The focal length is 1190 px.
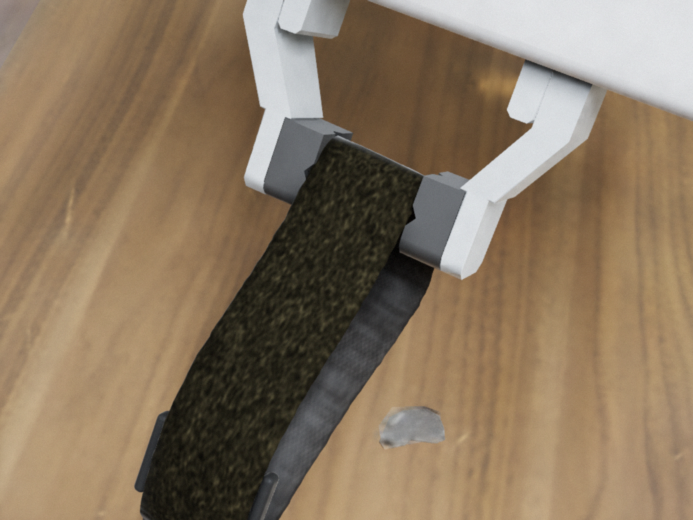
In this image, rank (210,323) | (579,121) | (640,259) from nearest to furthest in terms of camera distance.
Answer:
(579,121)
(210,323)
(640,259)

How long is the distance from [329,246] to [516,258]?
0.224m

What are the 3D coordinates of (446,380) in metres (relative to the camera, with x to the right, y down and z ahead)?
(0.035, 0.043, 0.419)

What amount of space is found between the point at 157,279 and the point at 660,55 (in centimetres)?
27.0

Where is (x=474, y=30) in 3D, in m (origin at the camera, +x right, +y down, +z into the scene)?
(0.024, -0.043, 0.225)

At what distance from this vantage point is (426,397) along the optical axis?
41.4cm

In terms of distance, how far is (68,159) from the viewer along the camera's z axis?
0.486 meters

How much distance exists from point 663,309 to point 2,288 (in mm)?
247

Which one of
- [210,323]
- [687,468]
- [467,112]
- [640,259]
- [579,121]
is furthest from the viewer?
[467,112]

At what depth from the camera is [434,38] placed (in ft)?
1.792

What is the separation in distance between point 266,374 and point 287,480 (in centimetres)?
3.5

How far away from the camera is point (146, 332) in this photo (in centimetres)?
42.9

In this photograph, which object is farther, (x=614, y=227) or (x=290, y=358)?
(x=614, y=227)

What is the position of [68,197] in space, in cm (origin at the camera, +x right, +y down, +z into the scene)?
(-11.1, -2.5, 47.2)

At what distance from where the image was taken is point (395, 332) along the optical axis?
0.916 ft

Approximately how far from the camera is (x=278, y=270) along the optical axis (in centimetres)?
24.6

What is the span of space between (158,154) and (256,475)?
0.276 meters

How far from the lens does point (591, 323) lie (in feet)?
1.439

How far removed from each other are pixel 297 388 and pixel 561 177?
0.913ft

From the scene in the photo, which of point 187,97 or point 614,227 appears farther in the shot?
point 187,97

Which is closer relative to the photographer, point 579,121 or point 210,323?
point 579,121

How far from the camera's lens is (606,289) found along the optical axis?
1.475 ft

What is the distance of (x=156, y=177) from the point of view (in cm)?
48.1
